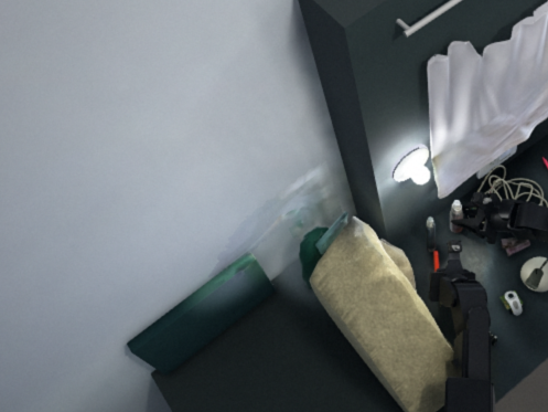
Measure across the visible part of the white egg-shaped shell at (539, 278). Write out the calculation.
Physical size ~ 7.7 cm
Opposite edges: (539, 257), (539, 291)
Size in pixels = 291 - 257 = 34 px
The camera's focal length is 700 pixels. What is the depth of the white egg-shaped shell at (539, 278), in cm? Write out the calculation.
Depth = focal length * physical size / size in pixels = 700 * 7.7 / 34 = 158.5 cm
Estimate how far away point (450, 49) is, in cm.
118.8
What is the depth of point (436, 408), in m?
1.457
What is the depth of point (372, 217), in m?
1.661
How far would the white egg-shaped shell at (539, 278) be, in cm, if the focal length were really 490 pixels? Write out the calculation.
Depth = focal length * physical size / size in pixels = 490 * 7.7 / 34 = 111.0 cm
